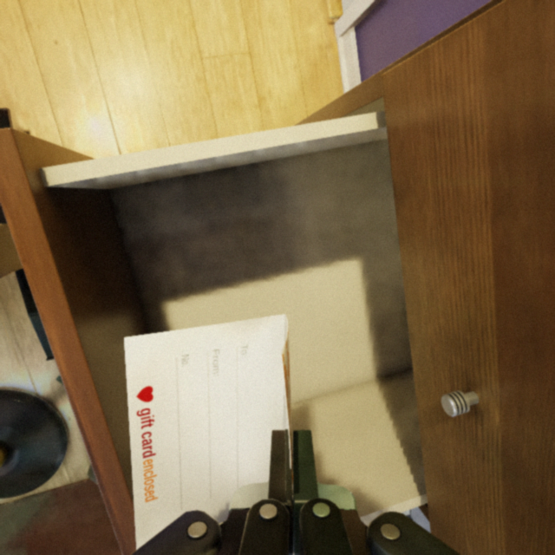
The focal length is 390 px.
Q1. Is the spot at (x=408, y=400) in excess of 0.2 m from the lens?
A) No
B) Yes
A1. B

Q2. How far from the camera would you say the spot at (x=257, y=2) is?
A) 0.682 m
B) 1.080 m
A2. B

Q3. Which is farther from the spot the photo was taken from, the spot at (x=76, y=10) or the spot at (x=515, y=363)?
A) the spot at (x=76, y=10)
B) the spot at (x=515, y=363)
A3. A

